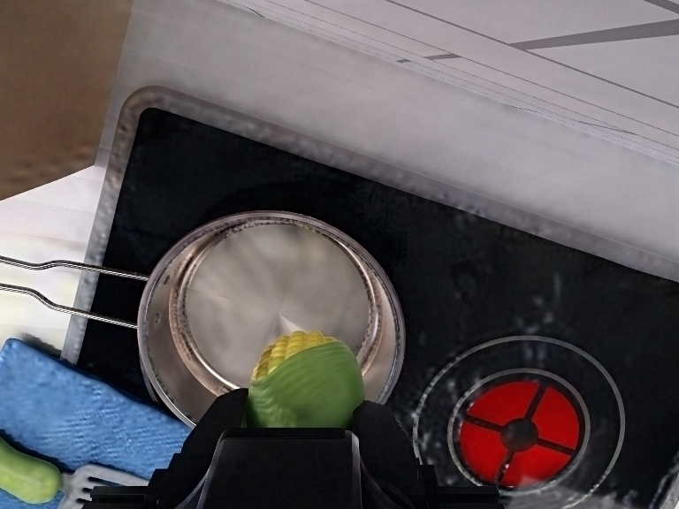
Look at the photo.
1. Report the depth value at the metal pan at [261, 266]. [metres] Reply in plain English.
Roughly 0.260m from the viewpoint.
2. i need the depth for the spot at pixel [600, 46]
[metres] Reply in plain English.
It's 0.048m away.
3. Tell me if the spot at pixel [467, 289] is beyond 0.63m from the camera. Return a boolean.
false
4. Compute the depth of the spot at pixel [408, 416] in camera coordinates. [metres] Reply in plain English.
About 0.279m from the camera.
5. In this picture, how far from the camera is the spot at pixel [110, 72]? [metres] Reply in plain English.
0.237m or so.
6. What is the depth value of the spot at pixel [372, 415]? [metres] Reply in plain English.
Close to 0.182m.
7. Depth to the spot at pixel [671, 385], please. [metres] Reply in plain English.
Looks like 0.275m.
